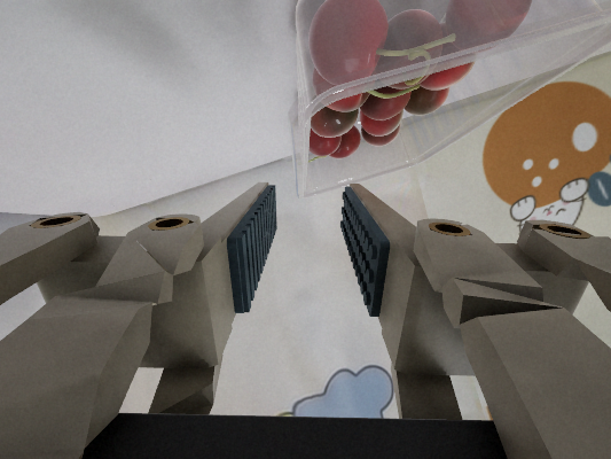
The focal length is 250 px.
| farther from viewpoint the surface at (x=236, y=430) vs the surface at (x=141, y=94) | surface at (x=141, y=94) |
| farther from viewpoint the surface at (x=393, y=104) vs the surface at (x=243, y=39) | surface at (x=393, y=104) |
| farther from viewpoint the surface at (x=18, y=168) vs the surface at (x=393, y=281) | surface at (x=18, y=168) |
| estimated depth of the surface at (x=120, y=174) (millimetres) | 193 |
